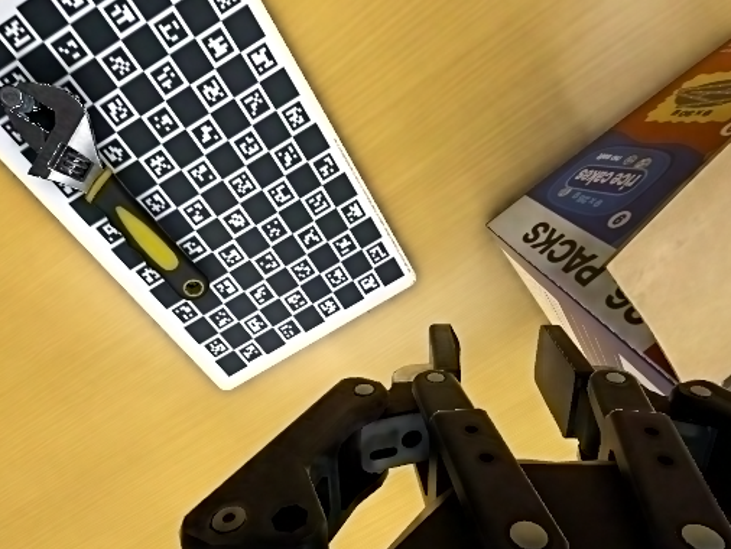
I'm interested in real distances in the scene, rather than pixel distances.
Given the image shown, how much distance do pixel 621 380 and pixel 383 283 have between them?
1.019ft

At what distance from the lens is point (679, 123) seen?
13.12 inches

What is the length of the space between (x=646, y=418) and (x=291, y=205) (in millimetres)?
325

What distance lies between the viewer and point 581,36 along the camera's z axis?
36.6cm

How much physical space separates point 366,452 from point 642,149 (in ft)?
1.060

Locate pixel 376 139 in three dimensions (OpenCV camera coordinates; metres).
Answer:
(0.010, -0.099, 0.383)

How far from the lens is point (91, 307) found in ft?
1.367

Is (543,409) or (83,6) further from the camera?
(543,409)

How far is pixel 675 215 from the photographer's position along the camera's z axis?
167 mm

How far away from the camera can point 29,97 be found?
1.064ft

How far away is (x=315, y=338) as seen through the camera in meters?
0.433

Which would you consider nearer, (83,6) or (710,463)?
(710,463)

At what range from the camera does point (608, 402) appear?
107 mm

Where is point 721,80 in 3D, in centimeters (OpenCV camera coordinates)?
(24.5, -13.1, 33.8)

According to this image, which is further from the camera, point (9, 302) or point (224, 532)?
point (9, 302)

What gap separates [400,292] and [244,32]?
22.4 cm

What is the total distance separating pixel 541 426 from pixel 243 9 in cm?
46.8

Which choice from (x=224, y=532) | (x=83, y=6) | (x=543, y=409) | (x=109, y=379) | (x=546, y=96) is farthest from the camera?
(x=543, y=409)

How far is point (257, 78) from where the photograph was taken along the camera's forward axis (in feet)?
1.160

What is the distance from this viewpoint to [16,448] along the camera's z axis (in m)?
0.466

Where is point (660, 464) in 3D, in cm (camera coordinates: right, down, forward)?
(5.2, 3.4, 8.0)

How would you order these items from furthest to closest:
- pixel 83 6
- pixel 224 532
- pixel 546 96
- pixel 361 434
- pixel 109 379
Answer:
pixel 109 379 > pixel 546 96 > pixel 83 6 > pixel 361 434 > pixel 224 532

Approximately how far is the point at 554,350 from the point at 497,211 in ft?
0.930
